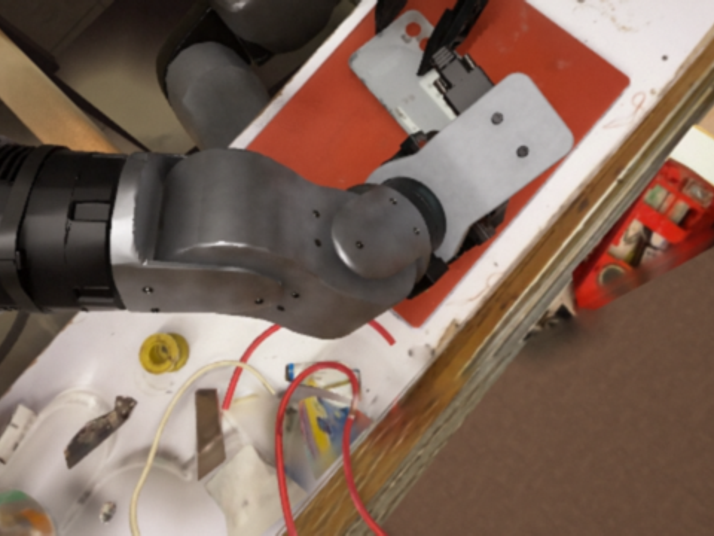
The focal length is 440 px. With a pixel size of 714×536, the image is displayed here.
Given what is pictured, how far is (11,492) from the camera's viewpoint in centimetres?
34.7

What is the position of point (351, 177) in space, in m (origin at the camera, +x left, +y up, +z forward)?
(0.004, 0.073, 0.359)

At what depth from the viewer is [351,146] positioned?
363mm

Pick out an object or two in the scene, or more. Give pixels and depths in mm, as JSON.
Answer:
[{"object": "looped red cable", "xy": [298, 380], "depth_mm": 322}, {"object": "yellow spool", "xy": [171, 359], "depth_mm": 339}, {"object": "cream cable", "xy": [148, 468], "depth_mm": 303}]

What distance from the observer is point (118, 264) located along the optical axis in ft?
0.475

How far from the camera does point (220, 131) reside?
46.1 centimetres

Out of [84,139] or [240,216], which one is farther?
[84,139]

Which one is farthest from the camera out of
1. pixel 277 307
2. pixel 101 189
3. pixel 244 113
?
pixel 244 113

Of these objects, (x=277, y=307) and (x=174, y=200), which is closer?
(x=174, y=200)

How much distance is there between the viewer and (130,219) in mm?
144

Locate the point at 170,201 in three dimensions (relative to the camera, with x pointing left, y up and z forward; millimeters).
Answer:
(67, 24, 162)

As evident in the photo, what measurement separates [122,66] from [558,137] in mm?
804

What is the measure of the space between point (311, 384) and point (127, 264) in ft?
0.696

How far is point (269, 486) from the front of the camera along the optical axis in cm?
32.9

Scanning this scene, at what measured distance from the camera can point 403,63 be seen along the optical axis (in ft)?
1.172

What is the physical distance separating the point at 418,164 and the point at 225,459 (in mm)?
264

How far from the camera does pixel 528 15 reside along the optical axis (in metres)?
0.361

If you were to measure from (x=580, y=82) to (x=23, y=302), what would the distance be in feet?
1.262
